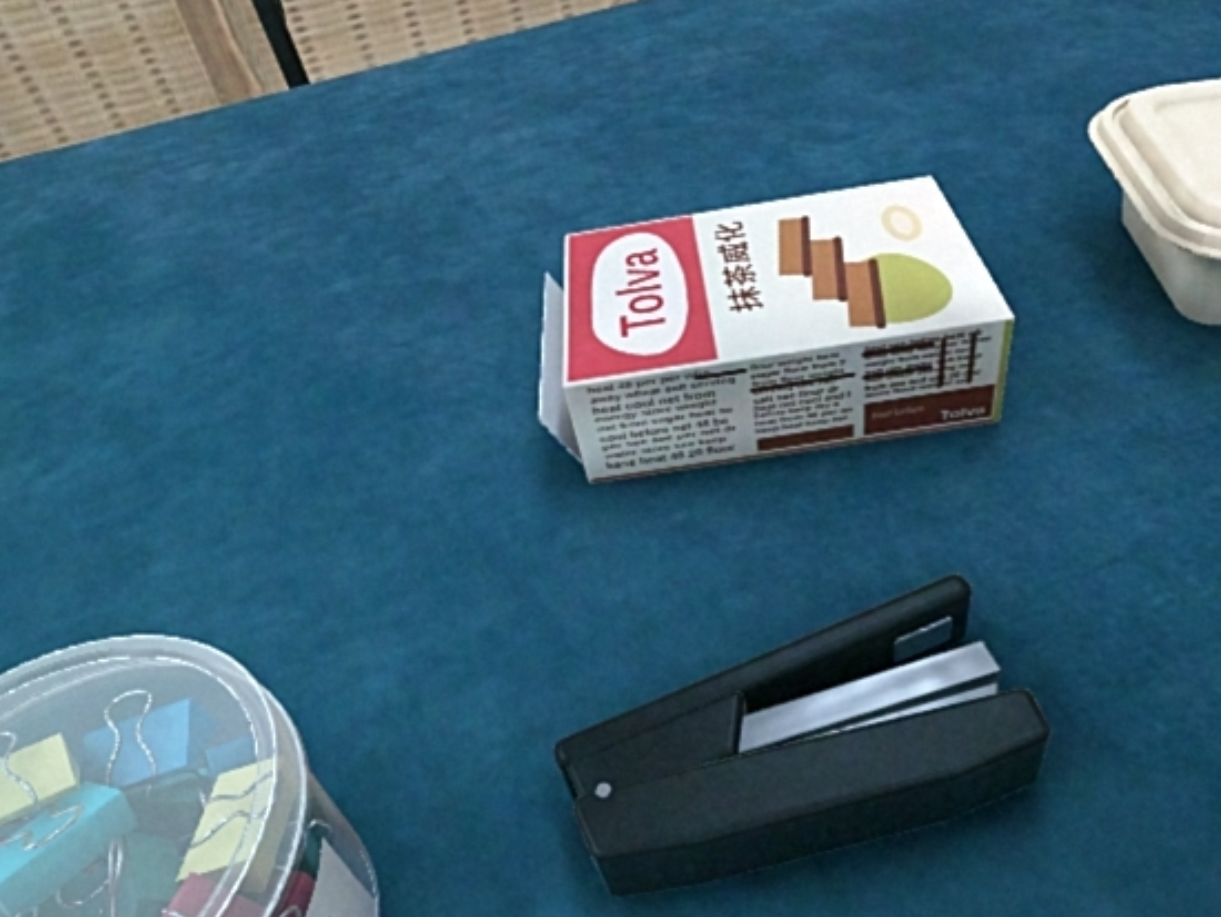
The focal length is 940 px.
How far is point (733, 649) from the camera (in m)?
0.284
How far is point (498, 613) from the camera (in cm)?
30.6
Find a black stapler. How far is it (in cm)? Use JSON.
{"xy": [731, 747], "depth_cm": 23.2}
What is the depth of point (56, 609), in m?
0.333
